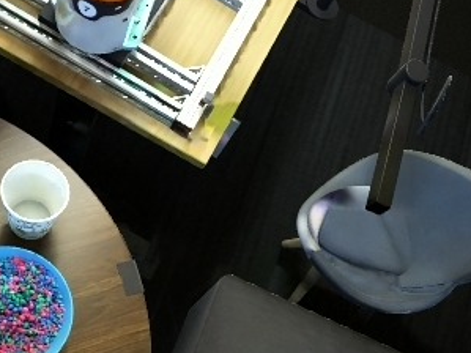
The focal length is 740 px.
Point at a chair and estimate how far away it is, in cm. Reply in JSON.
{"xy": [440, 238], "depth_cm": 182.0}
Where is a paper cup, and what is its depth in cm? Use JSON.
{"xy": [46, 191], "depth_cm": 104.1}
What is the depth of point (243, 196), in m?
2.392
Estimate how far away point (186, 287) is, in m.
2.229
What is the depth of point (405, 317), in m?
2.436
